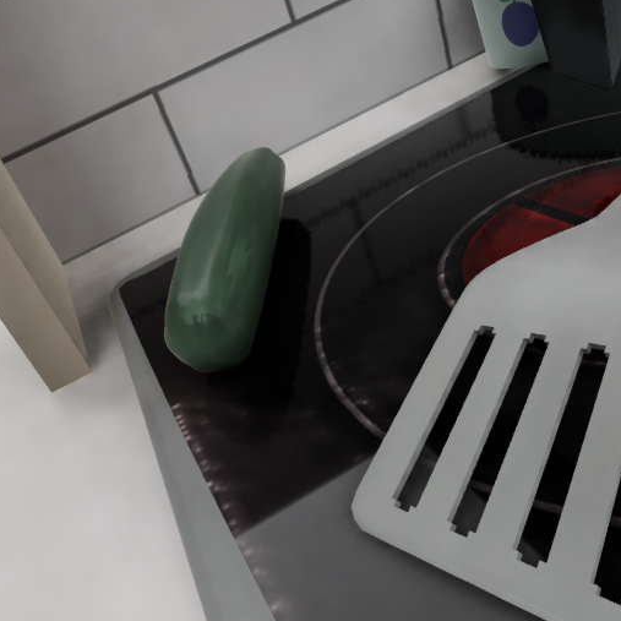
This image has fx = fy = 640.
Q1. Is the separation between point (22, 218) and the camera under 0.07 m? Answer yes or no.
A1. no

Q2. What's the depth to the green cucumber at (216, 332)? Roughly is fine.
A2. approximately 0.10 m

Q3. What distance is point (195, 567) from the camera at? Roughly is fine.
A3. approximately 0.08 m

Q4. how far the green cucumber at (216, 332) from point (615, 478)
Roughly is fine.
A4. approximately 0.06 m

